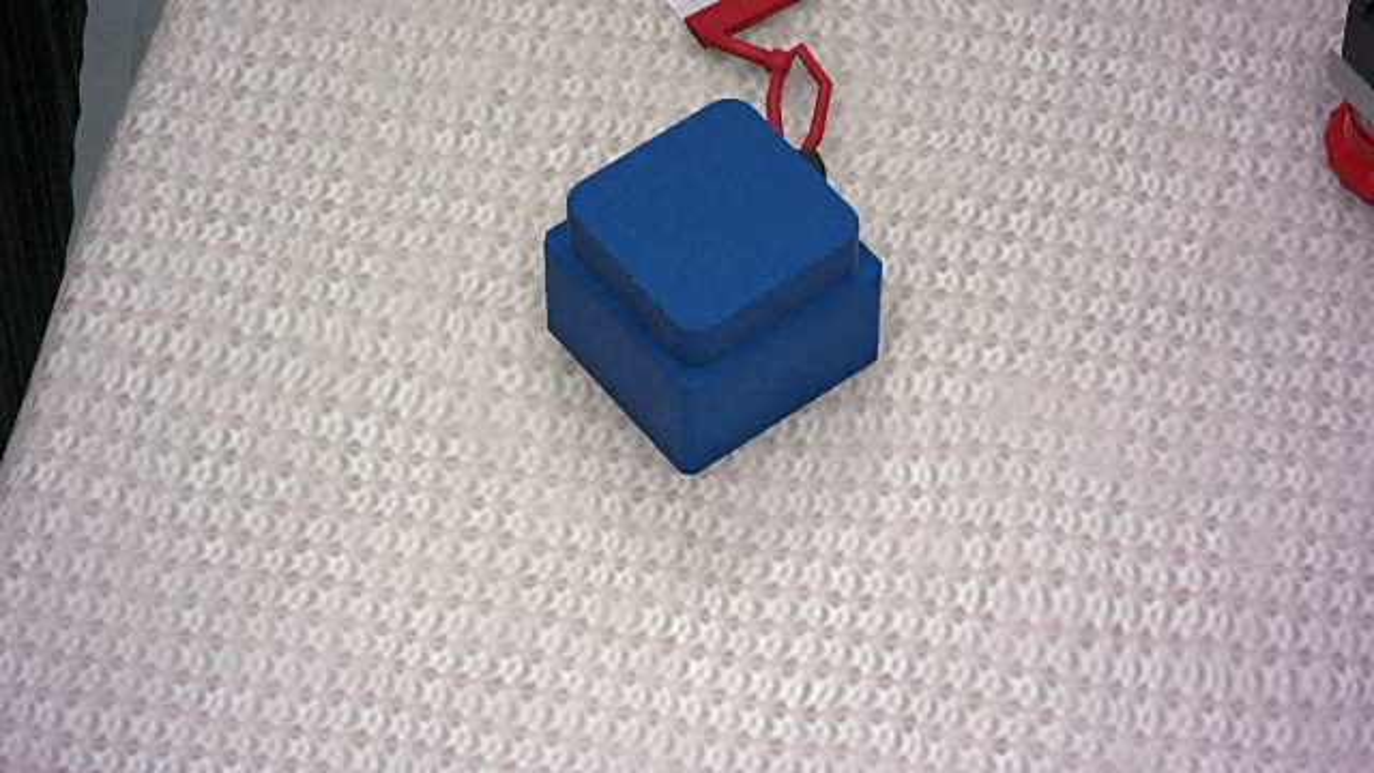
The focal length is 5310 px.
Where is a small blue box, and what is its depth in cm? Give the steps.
Position in the image: (688, 265)
Opposite edges: (627, 152), (792, 414)
Apparent span = √((792 - 627)² + (414 - 152)²) = 310 px
True span ≈ 7.6 cm
Depth = focal length · true span / apparent span = 5310 · 7.6 / 310 = 130.2 cm
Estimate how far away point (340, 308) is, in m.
1.313
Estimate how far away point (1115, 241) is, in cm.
132.4
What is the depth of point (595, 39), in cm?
136.2
